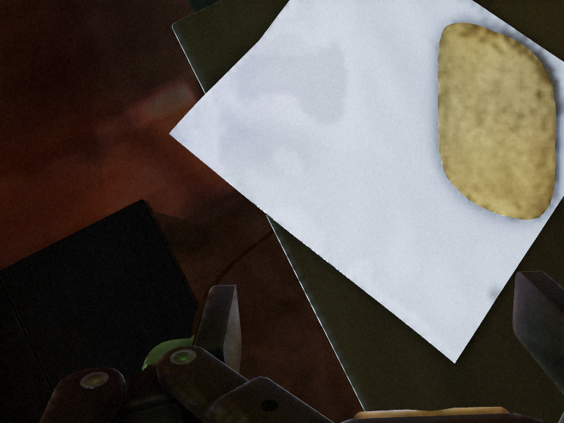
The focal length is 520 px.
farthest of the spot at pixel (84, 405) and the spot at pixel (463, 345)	The spot at pixel (463, 345).
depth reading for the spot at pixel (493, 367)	27.4 cm.
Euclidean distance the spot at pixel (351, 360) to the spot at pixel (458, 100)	14.8 cm.
